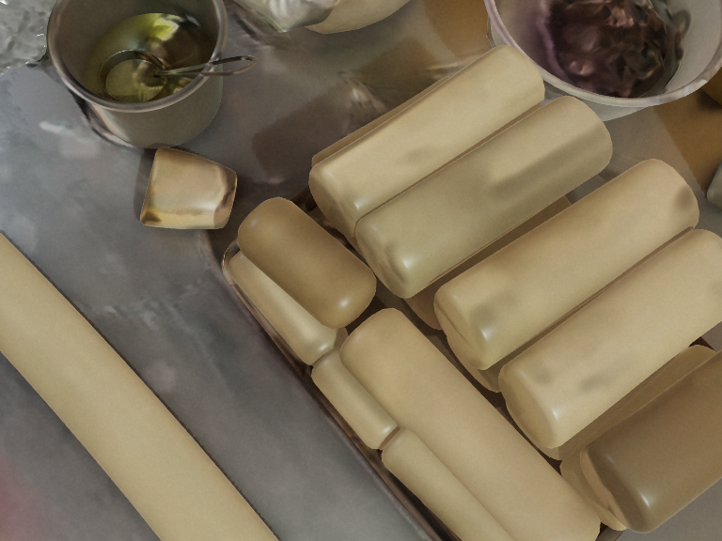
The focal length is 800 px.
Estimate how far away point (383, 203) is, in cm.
48.2
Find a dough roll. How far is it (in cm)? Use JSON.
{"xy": [526, 265], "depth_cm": 45.6}
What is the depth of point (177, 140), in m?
0.616
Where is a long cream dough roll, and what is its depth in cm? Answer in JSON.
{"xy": [54, 367], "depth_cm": 51.8}
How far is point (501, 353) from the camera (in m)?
0.451
